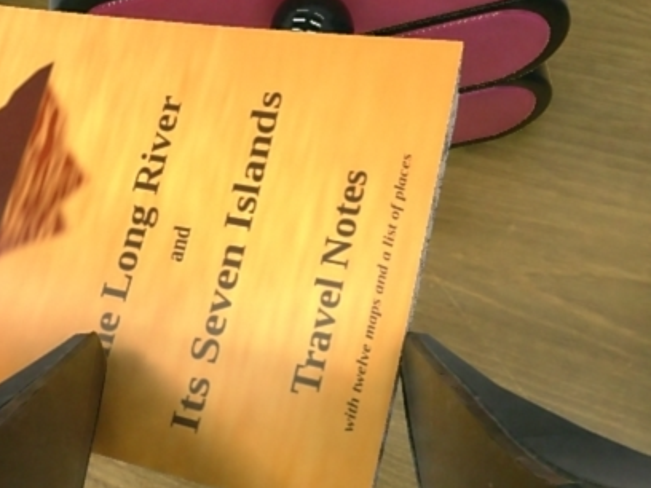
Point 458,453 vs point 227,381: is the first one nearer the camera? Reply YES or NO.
YES.
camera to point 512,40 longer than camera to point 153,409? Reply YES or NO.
YES.
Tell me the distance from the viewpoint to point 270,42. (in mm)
167 mm.
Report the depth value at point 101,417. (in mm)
149 mm.
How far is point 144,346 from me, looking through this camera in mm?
153 mm.
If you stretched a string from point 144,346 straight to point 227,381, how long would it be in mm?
21 mm.
